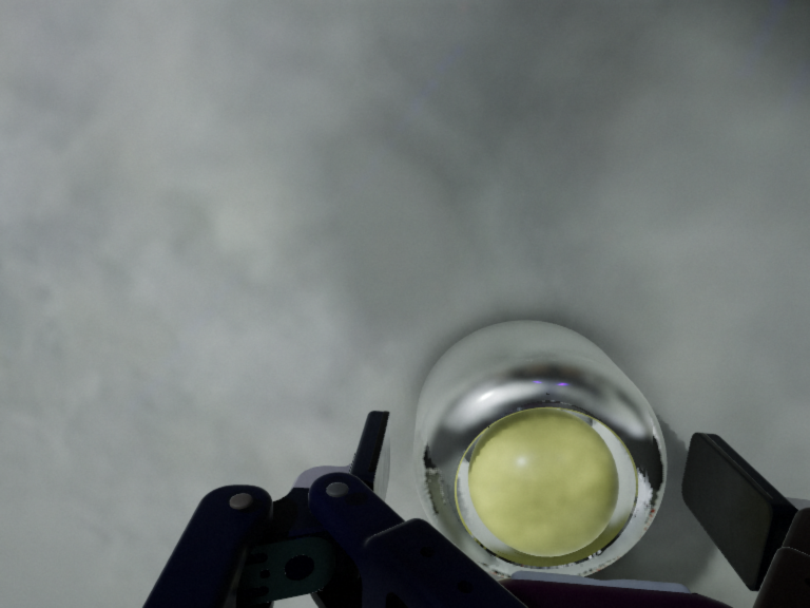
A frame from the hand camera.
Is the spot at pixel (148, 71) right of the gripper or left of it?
left
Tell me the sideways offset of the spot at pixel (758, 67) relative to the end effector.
68 mm right
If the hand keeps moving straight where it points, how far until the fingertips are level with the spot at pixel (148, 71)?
29 mm
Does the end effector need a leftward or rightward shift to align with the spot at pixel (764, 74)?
right
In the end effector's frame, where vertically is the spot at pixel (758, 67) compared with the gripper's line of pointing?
109 mm up
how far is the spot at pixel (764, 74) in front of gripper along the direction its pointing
30 mm
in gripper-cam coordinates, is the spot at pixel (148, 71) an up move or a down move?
up
